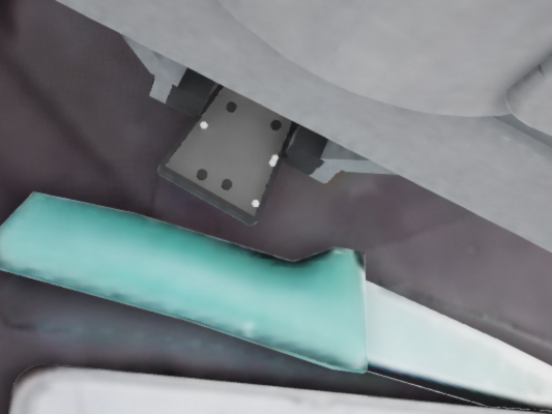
**Is the surface at x=336, y=111 less than 8 centimetres from the camera? True or false?**
false

**Estimate the camera's range to the teal handled knife @ x=291, y=309.**
Somewhere near 23.7 centimetres.

**depth from camera for the surface at x=215, y=7**
Roughly 16.0 centimetres from the viewpoint.

**The surface at x=369, y=305 is how far from the camera?**
Maybe 25.0 centimetres.

**Could you estimate how far the surface at x=350, y=123 is from the camera?**
Depth: 17.9 centimetres.

